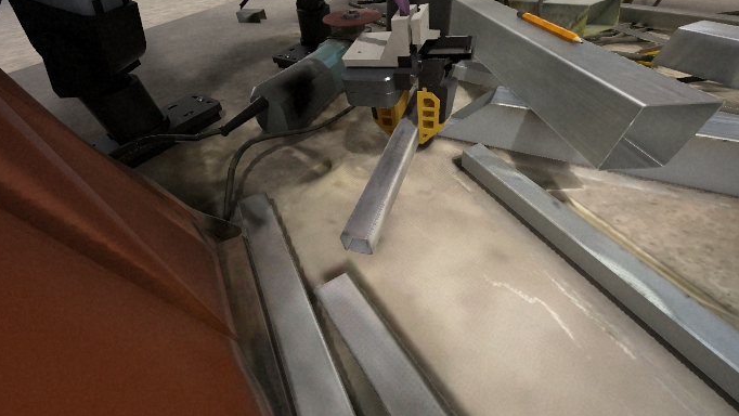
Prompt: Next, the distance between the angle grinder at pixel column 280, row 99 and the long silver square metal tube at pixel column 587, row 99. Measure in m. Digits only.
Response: 0.284

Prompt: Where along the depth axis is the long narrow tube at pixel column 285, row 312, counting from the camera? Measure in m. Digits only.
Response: 0.173

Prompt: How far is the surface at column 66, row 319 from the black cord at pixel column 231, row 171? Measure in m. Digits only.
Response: 0.200

